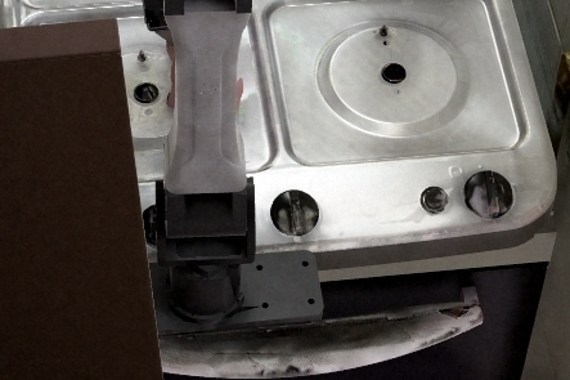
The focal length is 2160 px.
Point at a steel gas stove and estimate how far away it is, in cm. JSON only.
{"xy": [520, 246], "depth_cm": 209.4}
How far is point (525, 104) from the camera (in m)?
2.129
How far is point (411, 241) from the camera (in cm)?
203.6
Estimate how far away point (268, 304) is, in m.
1.856
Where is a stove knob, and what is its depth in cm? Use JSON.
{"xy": [494, 200], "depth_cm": 203.6}
